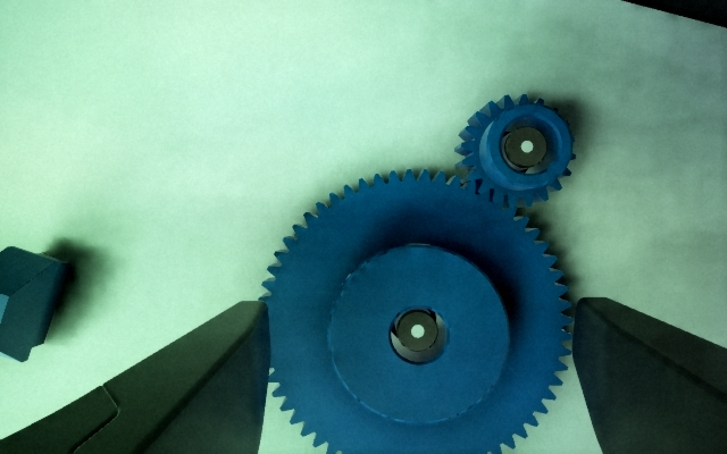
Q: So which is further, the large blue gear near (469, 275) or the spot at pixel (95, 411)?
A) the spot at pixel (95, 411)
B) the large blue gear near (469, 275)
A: B
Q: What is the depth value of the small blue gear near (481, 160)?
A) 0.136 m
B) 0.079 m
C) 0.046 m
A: A
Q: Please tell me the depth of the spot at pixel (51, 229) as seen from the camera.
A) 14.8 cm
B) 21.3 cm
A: A
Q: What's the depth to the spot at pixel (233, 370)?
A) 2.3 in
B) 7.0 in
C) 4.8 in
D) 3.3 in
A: D
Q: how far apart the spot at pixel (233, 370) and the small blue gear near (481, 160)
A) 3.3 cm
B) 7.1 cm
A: B
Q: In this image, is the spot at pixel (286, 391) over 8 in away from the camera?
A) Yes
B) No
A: B
